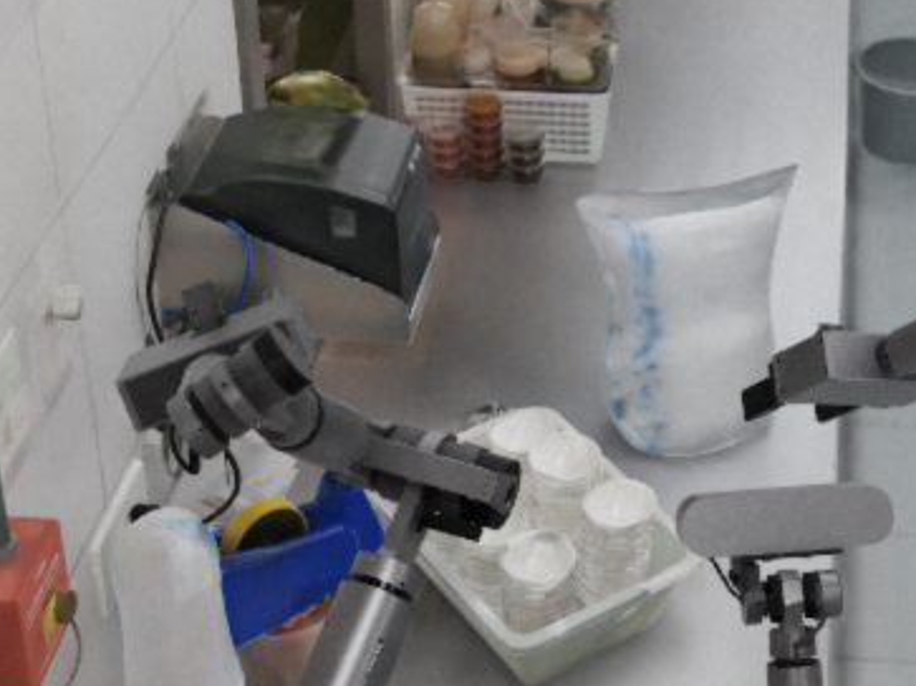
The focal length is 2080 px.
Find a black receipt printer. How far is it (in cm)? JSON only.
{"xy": [273, 162], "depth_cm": 187.7}
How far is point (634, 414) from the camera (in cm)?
233.8
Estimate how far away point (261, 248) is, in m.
1.877
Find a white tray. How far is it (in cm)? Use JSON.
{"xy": [536, 656], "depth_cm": 201.1}
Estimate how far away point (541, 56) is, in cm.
290.3
